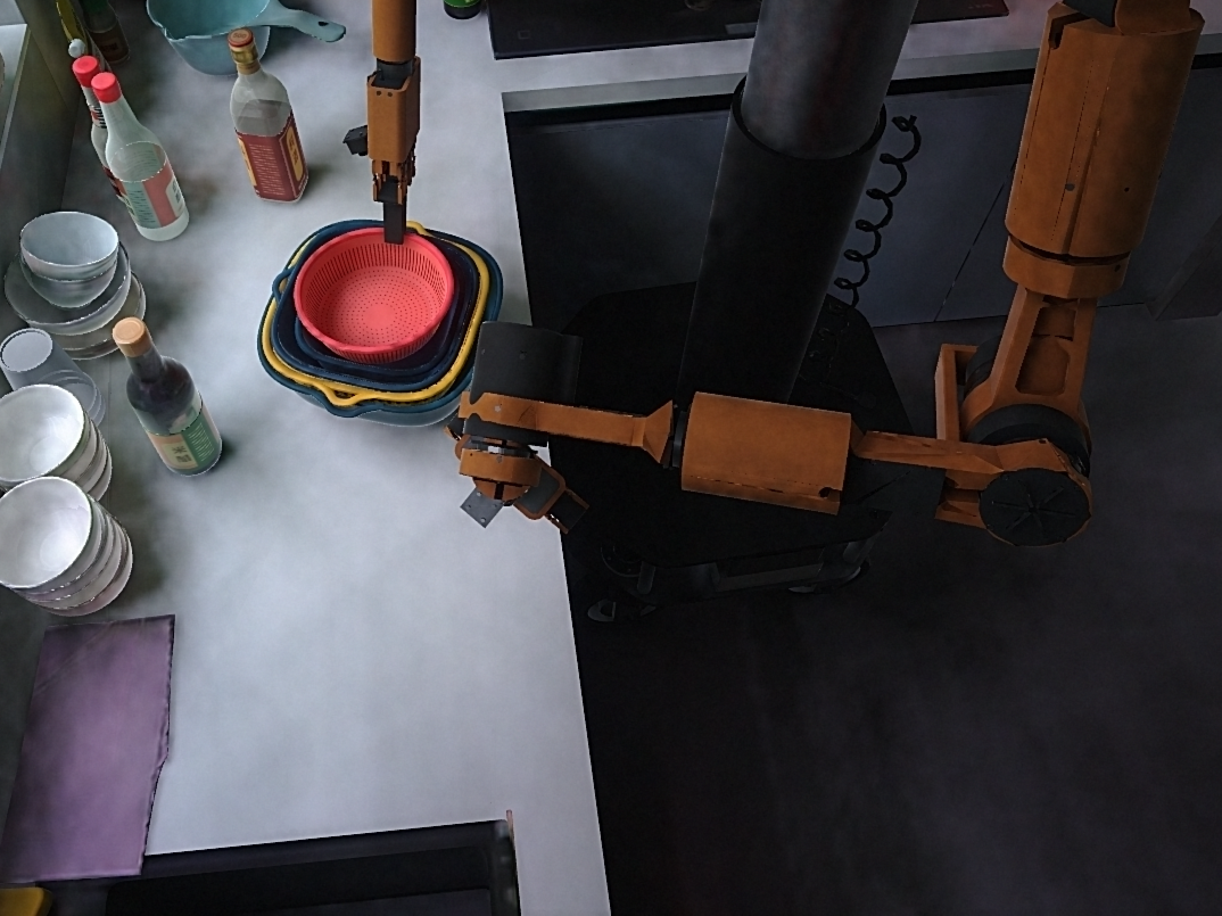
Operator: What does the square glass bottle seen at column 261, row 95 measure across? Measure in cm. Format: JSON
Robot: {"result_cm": 7}
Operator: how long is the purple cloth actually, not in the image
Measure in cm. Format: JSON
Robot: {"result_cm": 25}
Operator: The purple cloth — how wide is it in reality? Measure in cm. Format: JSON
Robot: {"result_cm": 14}
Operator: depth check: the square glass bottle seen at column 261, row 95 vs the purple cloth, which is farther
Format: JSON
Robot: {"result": "square glass bottle"}
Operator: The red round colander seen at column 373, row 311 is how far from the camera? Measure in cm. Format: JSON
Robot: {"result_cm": 125}
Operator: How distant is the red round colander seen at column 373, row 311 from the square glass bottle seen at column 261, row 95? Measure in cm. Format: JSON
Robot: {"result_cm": 30}
